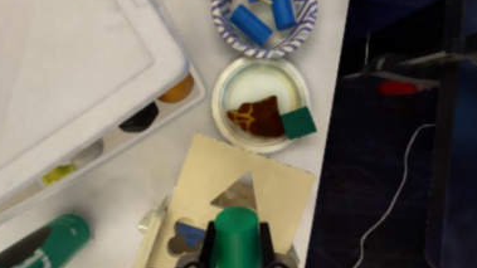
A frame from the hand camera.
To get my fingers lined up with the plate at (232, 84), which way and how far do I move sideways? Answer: left: 0.015 m
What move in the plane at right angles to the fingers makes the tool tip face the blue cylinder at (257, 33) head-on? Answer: right: 0.023 m, then up: 0.190 m
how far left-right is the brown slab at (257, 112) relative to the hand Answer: right: 0.024 m
